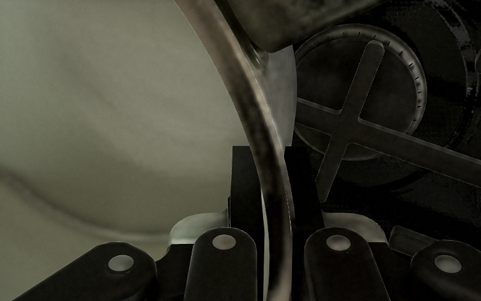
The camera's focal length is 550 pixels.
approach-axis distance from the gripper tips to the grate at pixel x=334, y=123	12 cm.
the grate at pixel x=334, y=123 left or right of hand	Right.
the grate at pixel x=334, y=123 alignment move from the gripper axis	4 cm right, then 4 cm down.
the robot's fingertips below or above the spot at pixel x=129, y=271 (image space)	Above.
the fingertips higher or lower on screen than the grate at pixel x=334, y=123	Lower.
